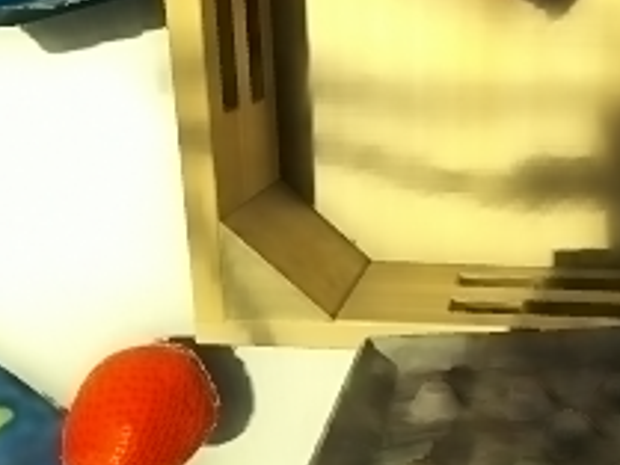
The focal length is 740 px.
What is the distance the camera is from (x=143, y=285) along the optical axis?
11.00 inches

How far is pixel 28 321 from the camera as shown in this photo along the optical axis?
29.6 centimetres

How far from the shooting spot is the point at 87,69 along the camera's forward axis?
0.26 m

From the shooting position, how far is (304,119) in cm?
24.3

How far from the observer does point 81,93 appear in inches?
10.40

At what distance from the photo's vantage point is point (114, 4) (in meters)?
0.25

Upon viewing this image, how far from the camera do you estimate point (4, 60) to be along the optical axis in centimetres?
26.8

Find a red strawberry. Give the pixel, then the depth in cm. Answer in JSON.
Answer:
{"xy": [105, 425], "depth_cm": 24.7}

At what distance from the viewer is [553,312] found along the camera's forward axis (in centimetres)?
20.7

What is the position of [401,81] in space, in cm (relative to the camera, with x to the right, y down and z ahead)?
(3.0, -4.7, 23.0)

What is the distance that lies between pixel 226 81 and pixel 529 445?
150 millimetres

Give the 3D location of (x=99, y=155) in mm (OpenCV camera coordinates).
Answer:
(-64, -26, 269)
